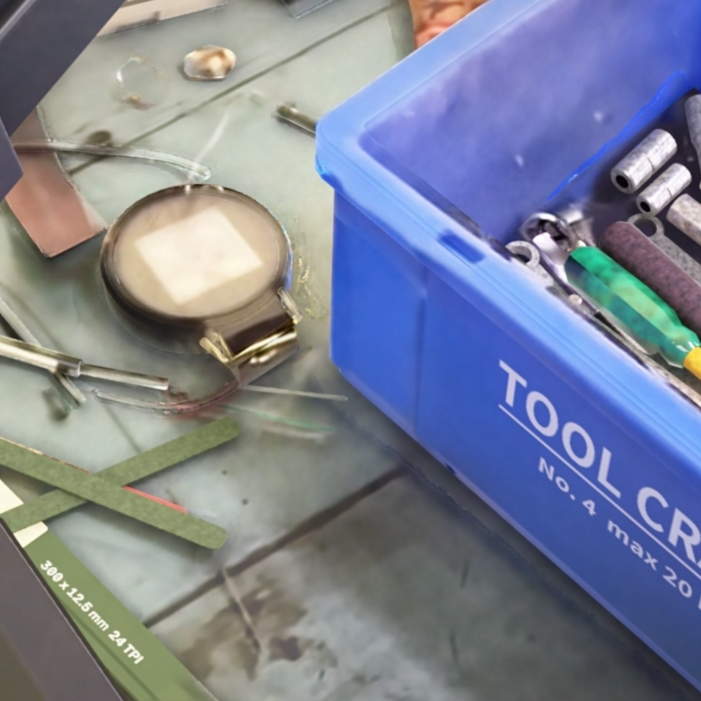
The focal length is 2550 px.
In this image, the depth of the brown strip at (54, 223) is roughly 1282mm.
From the look of it, the long green strip at (215, 537) is 1165mm from the camera.
From the spot at (462, 305) to the long green strip at (215, 537) it is 169mm.
The distance between the lens and the round dark-rimmed disc at (202, 296) is 1231mm.
The camera's distance to the spot at (546, 209) comes out to 1279mm.
Between the spot at (416, 4) and the spot at (462, 305), the one more in the foreground is the spot at (462, 305).
Straight-line distance, the round dark-rimmed disc at (202, 296) to the brown strip at (54, 223): 100mm.
